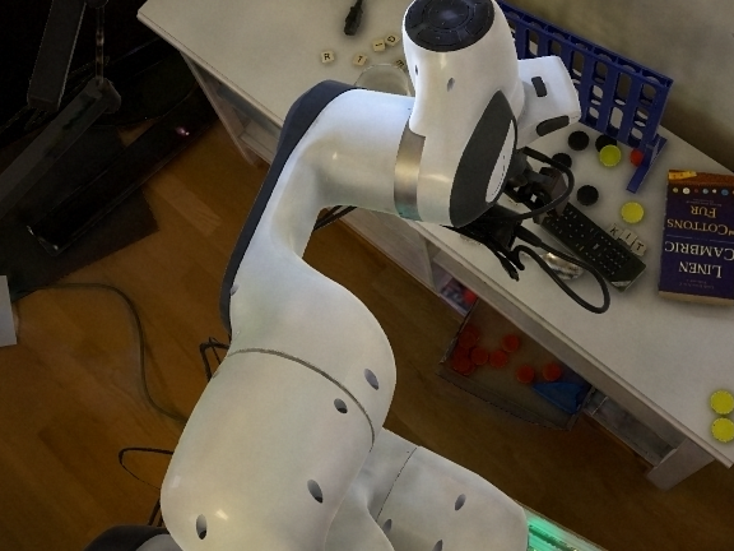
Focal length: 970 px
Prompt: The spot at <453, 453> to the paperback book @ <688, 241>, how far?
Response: Roughly 78 cm.

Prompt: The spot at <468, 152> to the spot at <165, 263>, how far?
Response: Roughly 159 cm.

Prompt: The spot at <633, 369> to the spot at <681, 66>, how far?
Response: Roughly 45 cm.

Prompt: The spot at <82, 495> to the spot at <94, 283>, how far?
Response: Roughly 48 cm.

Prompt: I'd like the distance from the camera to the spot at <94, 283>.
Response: Roughly 222 cm.

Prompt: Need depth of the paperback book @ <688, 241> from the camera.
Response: Roughly 141 cm.

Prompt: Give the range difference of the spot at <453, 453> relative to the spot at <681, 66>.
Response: Roughly 56 cm.

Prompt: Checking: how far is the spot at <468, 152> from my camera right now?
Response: Roughly 73 cm.

